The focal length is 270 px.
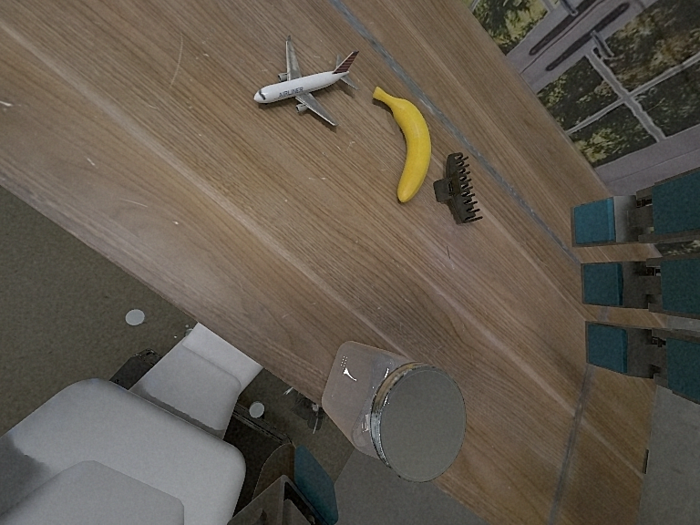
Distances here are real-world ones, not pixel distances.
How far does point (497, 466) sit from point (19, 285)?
1366mm

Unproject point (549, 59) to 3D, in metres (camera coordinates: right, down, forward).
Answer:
(0.393, -0.400, 0.528)

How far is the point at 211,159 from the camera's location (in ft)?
0.995

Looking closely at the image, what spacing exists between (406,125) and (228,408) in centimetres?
64.8

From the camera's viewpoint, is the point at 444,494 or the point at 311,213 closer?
the point at 311,213

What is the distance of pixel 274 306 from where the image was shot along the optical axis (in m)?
0.305

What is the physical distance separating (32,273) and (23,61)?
3.198 ft

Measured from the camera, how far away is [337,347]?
0.326 m

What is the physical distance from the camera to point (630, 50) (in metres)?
0.464

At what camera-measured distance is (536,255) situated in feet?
1.634

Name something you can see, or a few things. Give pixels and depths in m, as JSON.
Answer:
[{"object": "toy airplane", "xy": [289, 80], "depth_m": 0.332}, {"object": "clear jar", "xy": [348, 397], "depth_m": 0.248}, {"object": "banana", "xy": [408, 119], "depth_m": 0.394}]

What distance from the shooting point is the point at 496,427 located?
40.0cm

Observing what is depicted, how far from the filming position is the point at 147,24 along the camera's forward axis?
299 millimetres

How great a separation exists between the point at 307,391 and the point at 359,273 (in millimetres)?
153

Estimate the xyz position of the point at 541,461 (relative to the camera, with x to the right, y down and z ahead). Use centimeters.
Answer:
(30.4, 31.6, 42.5)

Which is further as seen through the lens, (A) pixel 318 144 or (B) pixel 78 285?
(B) pixel 78 285

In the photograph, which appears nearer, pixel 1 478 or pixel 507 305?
pixel 1 478

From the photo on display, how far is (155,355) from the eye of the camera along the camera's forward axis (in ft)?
2.478
